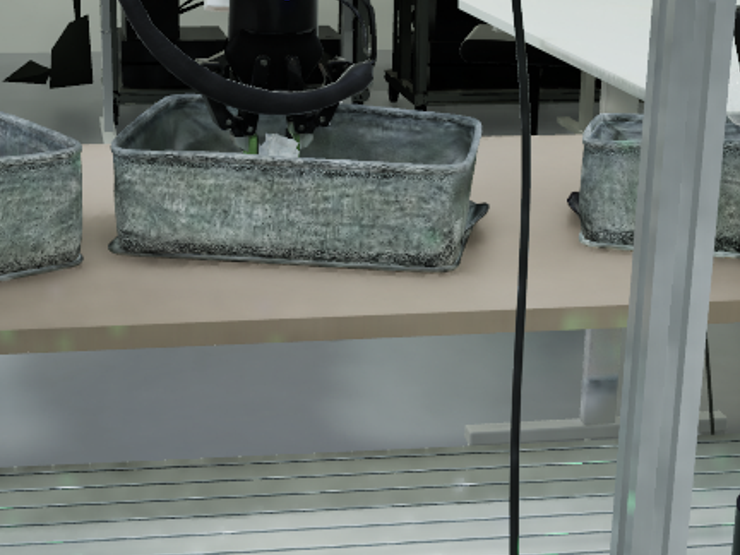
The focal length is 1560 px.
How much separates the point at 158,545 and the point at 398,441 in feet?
7.041

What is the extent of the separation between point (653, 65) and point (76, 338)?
60.9cm

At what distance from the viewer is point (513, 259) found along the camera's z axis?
4.059 feet

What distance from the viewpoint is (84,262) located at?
1203mm

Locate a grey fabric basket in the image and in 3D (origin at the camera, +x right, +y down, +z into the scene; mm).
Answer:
(194, 180), at (-135, -74, 1195)

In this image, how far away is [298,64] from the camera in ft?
4.241

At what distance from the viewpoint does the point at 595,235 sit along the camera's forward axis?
127.0 cm

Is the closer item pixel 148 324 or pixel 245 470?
pixel 148 324

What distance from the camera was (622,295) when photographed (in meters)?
1.151

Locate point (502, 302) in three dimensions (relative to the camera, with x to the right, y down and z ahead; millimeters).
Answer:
(96, 18, 1128)

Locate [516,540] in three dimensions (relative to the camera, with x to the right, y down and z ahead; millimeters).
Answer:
(60, 107, 635)

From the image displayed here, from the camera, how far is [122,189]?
3.962 ft

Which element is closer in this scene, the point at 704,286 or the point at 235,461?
the point at 704,286

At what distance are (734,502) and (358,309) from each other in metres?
0.310

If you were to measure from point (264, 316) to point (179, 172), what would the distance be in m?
0.170

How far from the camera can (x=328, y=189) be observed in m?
1.185

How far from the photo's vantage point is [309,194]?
3.897 feet

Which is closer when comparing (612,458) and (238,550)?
(238,550)
